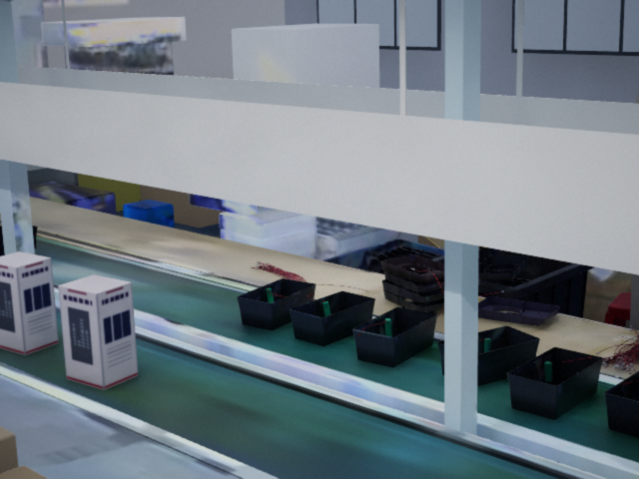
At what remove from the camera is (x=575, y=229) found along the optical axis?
2088mm

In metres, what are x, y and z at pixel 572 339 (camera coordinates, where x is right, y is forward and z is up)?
(0.808, 3.328, -0.320)

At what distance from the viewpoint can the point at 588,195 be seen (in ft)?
6.74

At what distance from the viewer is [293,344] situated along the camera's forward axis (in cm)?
338.1

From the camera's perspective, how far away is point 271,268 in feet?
13.91

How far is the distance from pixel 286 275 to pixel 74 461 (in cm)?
169.4

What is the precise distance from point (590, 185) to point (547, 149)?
11.7 centimetres

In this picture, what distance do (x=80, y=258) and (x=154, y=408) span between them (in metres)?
1.80

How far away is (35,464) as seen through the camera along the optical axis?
2549 millimetres

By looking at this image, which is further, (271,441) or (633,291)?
(633,291)

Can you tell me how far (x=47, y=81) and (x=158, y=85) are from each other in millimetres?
732

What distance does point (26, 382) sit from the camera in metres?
3.08

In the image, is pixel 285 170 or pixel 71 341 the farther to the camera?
pixel 71 341

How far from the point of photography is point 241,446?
2638mm

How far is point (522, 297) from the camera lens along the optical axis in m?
3.86

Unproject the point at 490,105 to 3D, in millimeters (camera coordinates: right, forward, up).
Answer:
(449, 2732, 352)

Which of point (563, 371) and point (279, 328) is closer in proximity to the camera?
point (563, 371)

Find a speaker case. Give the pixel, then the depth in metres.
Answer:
(572, 379), 2.762 metres
